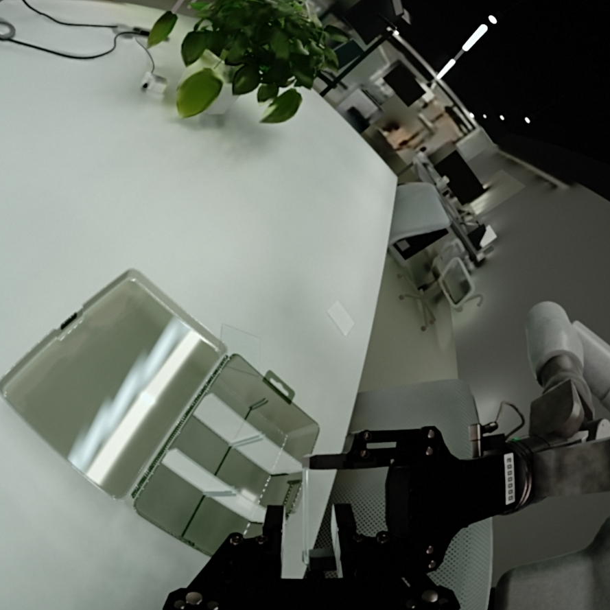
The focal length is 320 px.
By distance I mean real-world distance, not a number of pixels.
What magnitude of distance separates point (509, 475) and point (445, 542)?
0.227ft

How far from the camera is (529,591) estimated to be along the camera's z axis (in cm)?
22.5

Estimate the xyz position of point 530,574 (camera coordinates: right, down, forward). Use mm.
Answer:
(309, 362, 245)

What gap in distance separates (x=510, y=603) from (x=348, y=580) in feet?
1.412

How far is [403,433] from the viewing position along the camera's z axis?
0.546ft

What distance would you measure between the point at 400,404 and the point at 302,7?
0.705 meters

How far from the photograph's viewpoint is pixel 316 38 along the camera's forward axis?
0.427 m

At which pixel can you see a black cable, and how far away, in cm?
[73,57], 34.5 cm

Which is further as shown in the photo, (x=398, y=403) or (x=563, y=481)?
(x=398, y=403)

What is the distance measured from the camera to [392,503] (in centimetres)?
15.8

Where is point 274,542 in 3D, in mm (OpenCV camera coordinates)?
(-12, 92, 101)

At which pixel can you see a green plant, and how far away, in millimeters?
(202, 51), 386 millimeters

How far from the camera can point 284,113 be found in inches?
21.35

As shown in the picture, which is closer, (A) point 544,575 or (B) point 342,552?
(B) point 342,552

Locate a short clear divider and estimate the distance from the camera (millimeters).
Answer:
(305, 534), 121 millimeters

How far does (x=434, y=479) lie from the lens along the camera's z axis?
0.505ft

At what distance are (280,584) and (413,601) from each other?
43mm

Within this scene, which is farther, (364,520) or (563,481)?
(364,520)

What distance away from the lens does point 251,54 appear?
472 millimetres

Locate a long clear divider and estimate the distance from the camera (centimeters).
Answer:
(272, 458), 26.3 centimeters

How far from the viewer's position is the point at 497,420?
0.197 m
